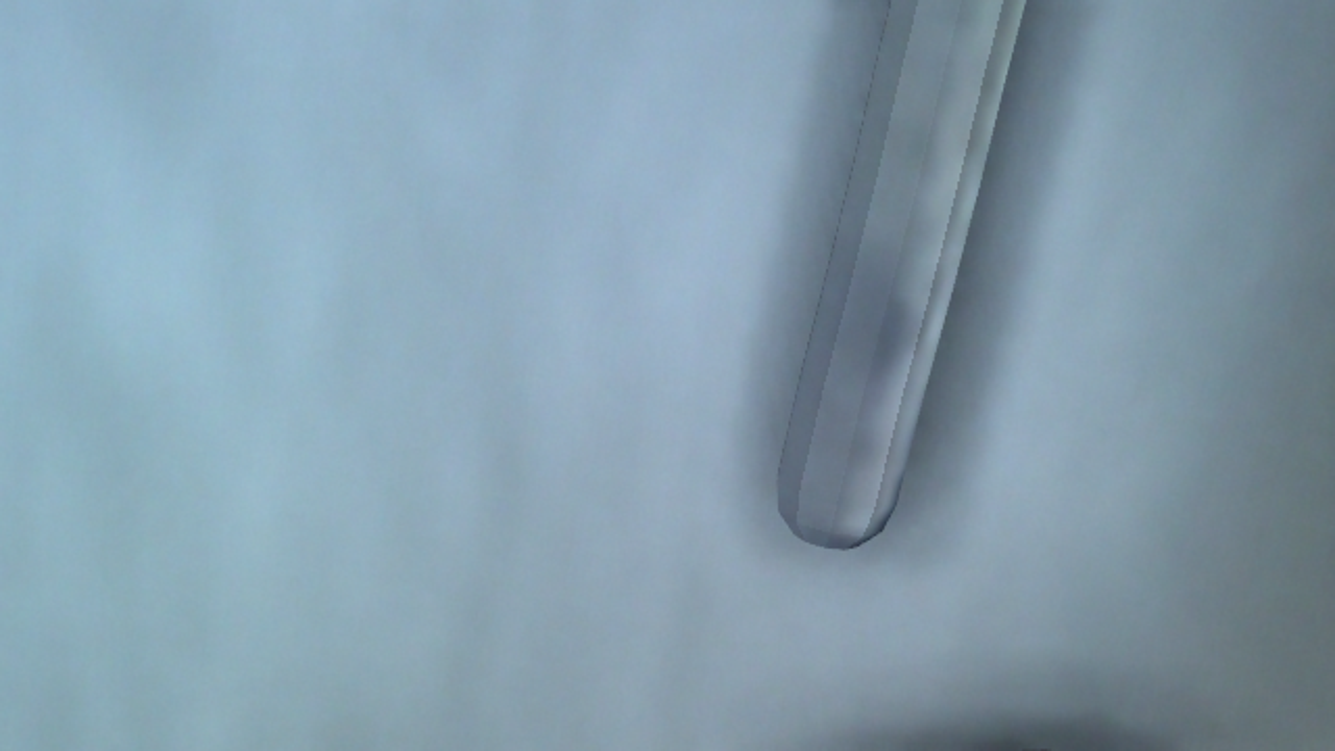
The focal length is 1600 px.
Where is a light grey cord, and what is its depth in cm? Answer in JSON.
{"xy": [881, 278], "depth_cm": 14.7}
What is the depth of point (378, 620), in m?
0.177
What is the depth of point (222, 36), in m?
0.169
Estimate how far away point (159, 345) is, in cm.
17.6
